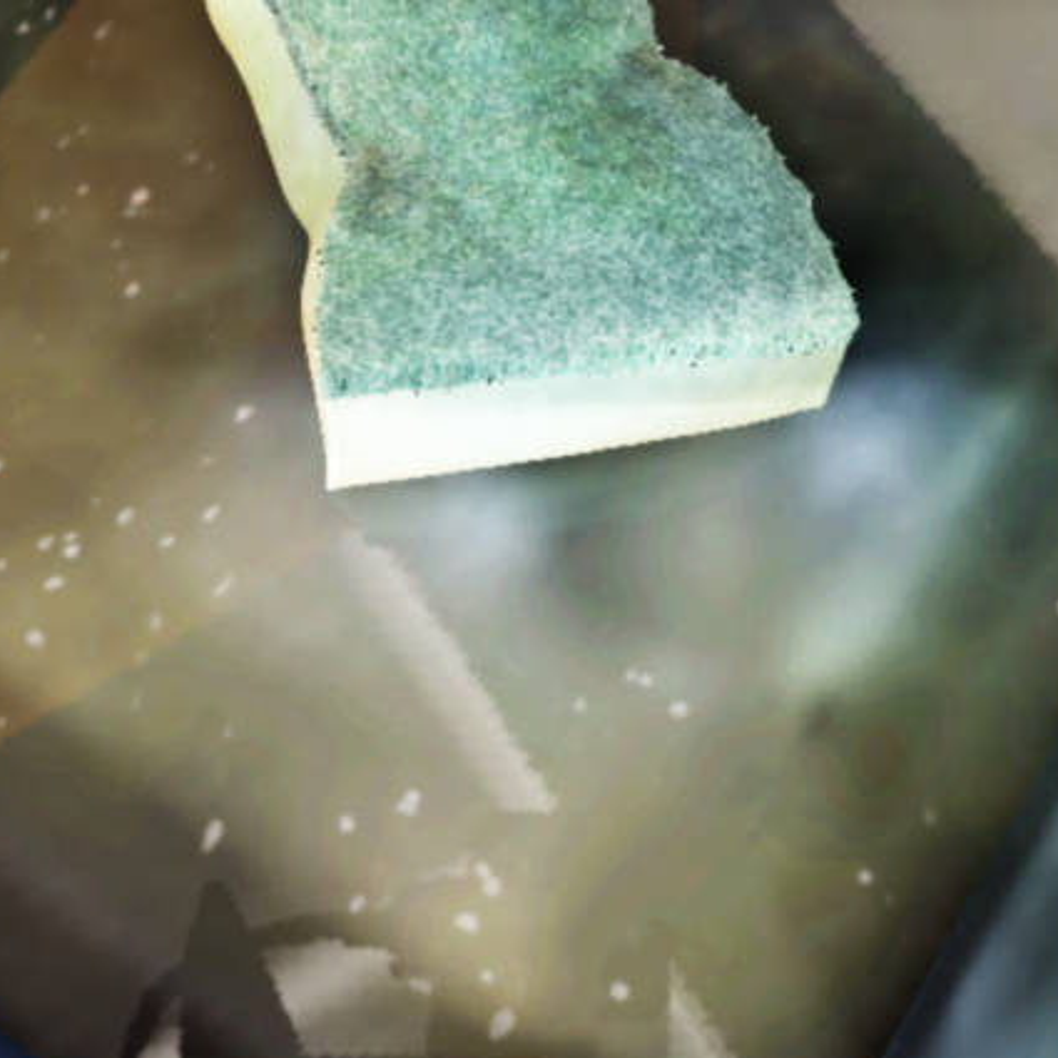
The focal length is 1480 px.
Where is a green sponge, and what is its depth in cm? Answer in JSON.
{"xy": [573, 302], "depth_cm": 14.3}
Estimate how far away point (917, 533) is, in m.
0.161
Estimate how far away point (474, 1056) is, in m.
0.148
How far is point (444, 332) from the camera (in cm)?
14.3
